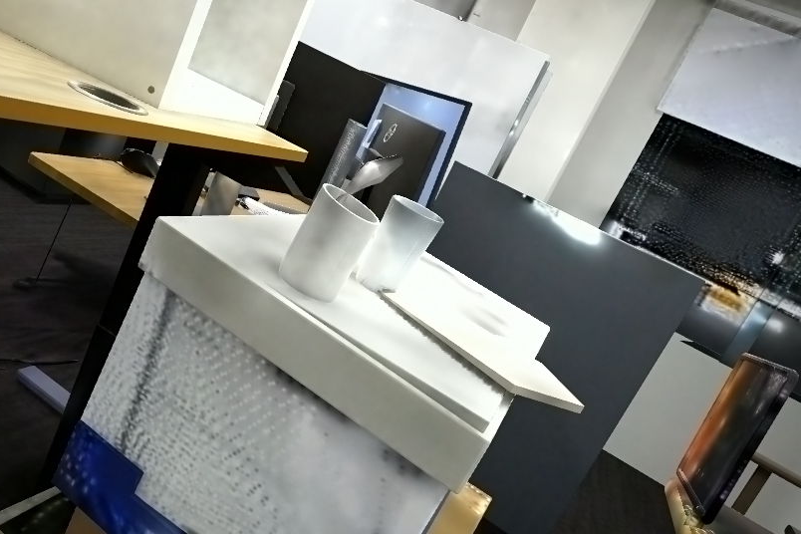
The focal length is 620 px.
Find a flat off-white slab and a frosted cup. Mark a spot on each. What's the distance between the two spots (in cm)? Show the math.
Flat off-white slab: pixel (451, 328), depth ≈ 61.4 cm
Frosted cup: pixel (414, 235), depth ≈ 62.4 cm
Gap in the image plane ≈ 9.9 cm
Depth gap = 62.4 − 61.4 = 1.0 cm
Straight-line distance = √(gap in the image plane² + depth gap²) = √(9.9² + 1.0²) = 10.0 cm
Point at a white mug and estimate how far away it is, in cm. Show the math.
Pixel: (333, 241)
Opposite edges: (300, 292), (354, 198)
Apparent span = √((354 − 300)² + (292 − 198)²) = 108 px
Actual span ≈ 10.1 cm
Distance from the camera = focal length × actual span ÷ apparent span = 620 × 10.1 ÷ 108 = 58.0 cm
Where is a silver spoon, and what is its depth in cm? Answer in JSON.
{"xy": [365, 176], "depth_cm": 57.3}
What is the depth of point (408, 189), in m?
1.135
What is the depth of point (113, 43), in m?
0.826
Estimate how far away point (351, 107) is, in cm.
152.2
